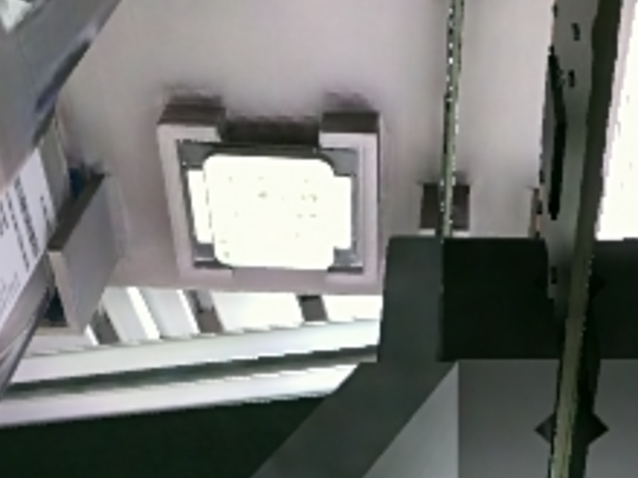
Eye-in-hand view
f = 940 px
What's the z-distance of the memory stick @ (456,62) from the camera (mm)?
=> 240 millimetres
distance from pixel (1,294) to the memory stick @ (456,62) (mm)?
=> 133 millimetres
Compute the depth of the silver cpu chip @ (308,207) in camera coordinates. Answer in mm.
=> 294 millimetres
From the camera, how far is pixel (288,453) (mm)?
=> 67 millimetres
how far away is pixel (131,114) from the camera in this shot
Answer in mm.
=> 299 millimetres
